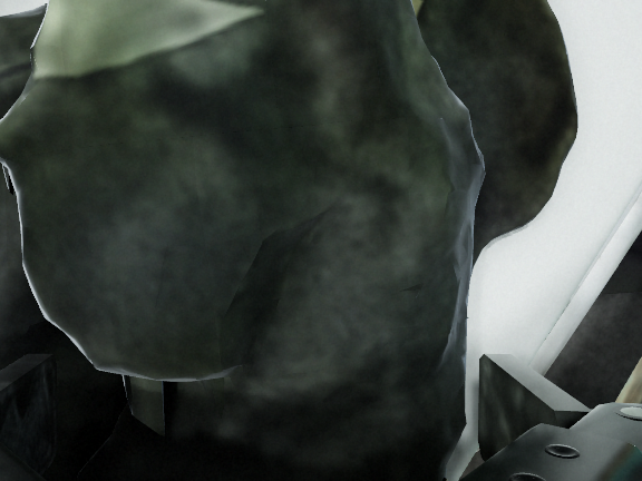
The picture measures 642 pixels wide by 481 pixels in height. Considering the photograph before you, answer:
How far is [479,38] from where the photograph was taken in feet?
0.602

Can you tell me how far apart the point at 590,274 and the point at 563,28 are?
0.300 meters

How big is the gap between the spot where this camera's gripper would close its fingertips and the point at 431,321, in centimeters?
3.9

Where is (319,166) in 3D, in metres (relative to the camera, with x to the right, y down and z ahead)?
(0.000, -0.015, 0.130)

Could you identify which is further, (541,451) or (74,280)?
(74,280)

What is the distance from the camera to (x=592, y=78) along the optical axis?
0.194m

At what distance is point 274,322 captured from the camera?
0.140 metres

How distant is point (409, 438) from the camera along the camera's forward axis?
15.4cm

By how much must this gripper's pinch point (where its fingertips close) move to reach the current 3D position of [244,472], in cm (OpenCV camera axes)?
(-0.6, 2.0, 0.0)

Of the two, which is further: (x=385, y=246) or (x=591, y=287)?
(x=591, y=287)

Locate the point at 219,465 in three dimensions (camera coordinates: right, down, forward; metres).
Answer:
(-0.023, 0.051, 0.147)

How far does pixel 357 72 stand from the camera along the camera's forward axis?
0.127m

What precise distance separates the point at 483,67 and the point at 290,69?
0.255 ft

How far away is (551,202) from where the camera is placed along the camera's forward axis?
19.7cm

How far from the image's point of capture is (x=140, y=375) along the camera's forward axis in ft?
0.442

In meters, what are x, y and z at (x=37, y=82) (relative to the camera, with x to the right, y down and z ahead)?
(-0.057, -0.031, 0.127)

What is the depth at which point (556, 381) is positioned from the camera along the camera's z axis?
1.078 meters

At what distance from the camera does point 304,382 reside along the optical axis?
141mm

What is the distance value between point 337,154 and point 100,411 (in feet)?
0.310

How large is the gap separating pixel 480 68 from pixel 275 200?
0.282ft

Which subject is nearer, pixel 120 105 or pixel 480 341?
pixel 120 105

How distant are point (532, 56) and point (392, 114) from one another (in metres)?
0.075

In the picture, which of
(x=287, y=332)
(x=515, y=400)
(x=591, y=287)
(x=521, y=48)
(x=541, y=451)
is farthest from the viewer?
(x=591, y=287)

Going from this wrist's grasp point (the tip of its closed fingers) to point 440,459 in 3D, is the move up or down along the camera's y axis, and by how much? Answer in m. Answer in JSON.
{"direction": "down", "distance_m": 0.019}

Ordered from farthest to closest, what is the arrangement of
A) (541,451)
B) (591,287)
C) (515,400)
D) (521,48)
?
(591,287), (521,48), (515,400), (541,451)

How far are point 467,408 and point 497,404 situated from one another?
81 mm

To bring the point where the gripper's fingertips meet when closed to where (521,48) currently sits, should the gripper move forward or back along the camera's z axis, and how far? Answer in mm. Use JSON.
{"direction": "forward", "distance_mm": 39}
